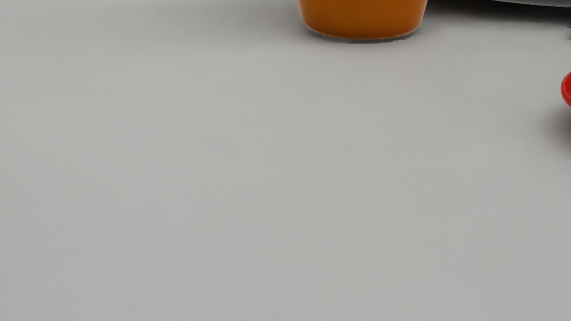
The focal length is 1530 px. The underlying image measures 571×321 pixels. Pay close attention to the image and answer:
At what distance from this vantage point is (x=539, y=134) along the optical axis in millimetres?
535

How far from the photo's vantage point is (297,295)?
1.354 ft

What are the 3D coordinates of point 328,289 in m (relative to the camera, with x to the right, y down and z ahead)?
(0.012, 0.035, 0.416)

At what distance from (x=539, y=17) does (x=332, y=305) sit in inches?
12.01

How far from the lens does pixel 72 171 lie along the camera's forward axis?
49.7cm

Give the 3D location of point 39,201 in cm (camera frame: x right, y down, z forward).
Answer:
(-7.6, 1.3, 47.3)

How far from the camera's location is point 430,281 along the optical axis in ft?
1.39

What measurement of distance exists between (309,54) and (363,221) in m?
0.17

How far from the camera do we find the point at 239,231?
45.3cm

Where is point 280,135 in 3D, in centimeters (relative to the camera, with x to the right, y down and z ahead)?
(-0.2, -0.9, 53.1)

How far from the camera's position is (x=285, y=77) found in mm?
592

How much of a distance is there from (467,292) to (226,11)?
0.968 ft

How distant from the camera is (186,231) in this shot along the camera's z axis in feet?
1.48

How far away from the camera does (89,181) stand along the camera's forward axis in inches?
19.26

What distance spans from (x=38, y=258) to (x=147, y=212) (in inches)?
1.74

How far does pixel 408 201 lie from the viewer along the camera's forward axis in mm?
476
